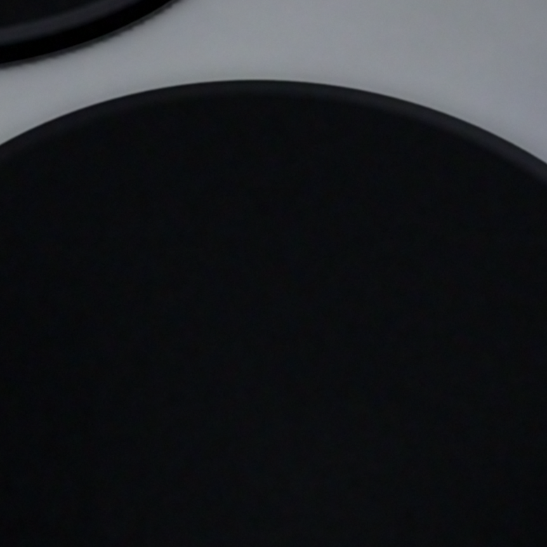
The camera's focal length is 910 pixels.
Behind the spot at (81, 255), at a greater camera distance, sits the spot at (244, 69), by 0.03 meters.
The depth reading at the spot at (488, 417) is 0.11 meters.
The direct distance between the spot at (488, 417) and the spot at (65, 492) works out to 0.05 meters.
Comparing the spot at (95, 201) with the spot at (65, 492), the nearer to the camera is the spot at (65, 492).
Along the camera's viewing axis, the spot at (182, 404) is 0.11 meters out.
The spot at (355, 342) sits 0.11 meters from the camera.
